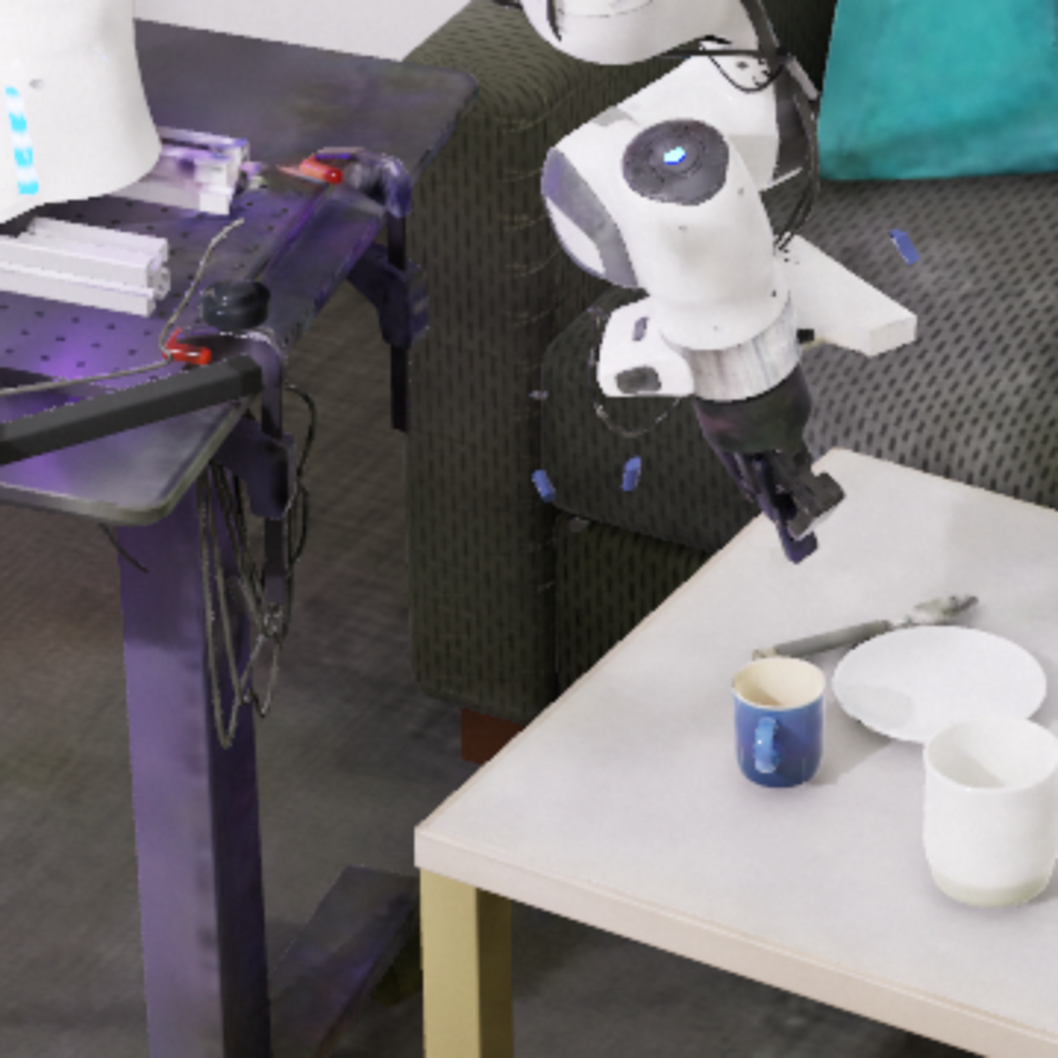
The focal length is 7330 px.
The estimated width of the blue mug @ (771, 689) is 0.2 feet.
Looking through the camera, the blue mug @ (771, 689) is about 15.8 feet away.
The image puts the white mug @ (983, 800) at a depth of 15.1 feet.
